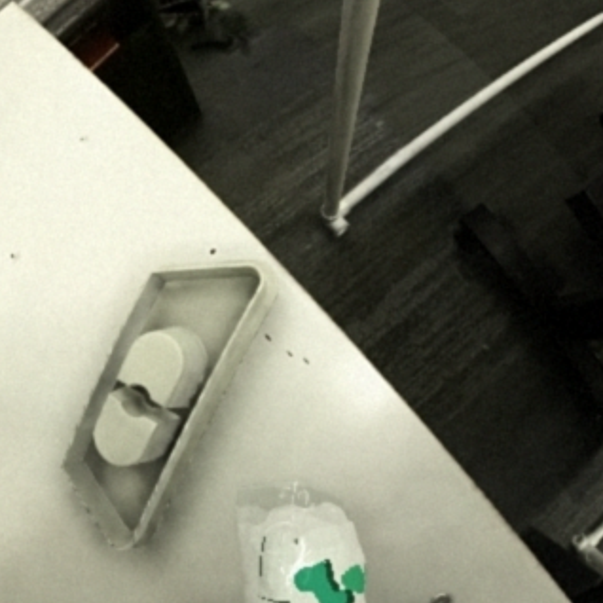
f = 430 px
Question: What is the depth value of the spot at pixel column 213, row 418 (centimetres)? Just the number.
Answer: 11.5

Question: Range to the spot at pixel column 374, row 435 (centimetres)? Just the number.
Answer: 11.4

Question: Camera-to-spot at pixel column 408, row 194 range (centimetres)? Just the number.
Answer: 100.3

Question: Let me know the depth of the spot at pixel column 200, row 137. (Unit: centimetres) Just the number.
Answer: 103.1

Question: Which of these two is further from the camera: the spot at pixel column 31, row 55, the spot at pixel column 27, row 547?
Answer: spot at pixel column 31, row 55

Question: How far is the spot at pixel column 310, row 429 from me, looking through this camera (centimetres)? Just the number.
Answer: 11.4

